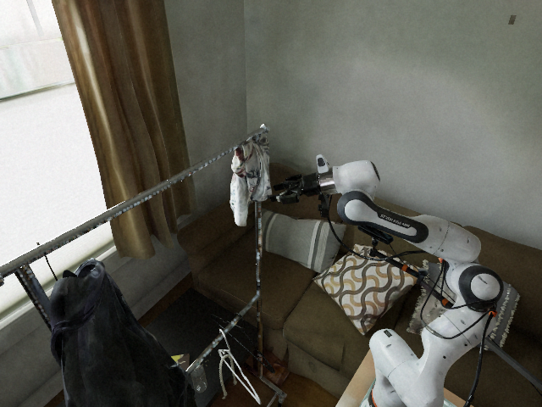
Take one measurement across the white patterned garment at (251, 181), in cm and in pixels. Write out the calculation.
Actual size ≈ 13.5 cm
Edge pixels: (231, 181), (270, 181)
Apparent size = 270 − 231 = 39 px
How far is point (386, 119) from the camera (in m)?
2.145
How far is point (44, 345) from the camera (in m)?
1.765
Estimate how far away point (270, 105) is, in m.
2.559
